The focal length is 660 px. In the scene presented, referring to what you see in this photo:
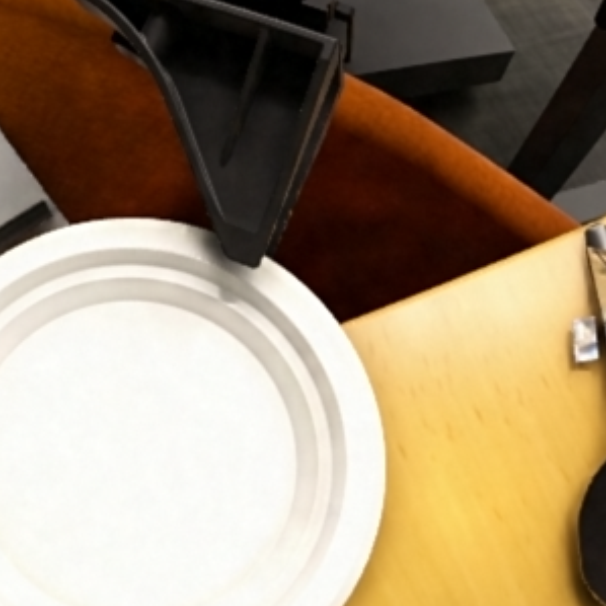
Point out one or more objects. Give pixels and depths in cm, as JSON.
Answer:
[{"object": "white plate", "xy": [179, 529], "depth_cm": 21.3}]

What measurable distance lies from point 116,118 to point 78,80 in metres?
0.036

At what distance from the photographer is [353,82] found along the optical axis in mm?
391

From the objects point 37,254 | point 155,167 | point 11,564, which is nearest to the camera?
point 11,564

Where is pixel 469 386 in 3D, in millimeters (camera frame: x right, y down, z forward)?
(62, 32, 242)

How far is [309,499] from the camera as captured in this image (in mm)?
216

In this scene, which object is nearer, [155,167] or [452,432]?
[452,432]

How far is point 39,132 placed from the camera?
0.372 metres

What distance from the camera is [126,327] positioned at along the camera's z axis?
0.776 ft

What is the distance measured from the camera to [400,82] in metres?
1.091

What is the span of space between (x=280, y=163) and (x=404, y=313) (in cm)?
7.6

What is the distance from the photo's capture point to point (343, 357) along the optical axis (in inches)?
8.87

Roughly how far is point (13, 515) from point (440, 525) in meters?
0.150

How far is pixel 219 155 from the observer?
8.60 inches

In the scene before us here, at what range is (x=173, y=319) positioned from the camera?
239mm

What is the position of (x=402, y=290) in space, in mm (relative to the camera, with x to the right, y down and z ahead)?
(75, -9, 492)

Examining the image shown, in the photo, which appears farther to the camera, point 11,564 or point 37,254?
point 37,254

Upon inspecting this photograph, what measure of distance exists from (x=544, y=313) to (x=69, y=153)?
296 mm
